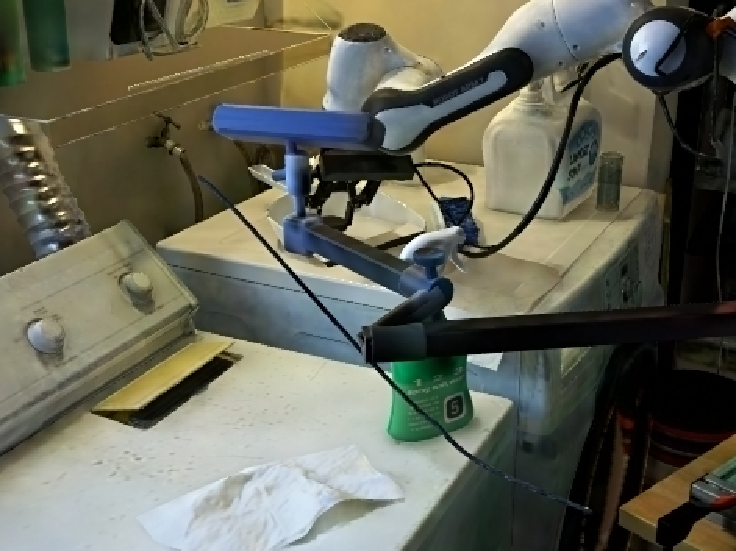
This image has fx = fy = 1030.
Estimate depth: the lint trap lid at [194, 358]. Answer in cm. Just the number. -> 147
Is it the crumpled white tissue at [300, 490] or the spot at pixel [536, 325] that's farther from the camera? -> crumpled white tissue at [300, 490]
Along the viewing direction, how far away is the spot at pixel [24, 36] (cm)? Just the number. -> 174
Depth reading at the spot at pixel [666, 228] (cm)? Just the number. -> 231
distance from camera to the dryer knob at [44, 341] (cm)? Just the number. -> 133
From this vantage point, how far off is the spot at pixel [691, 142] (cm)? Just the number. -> 228
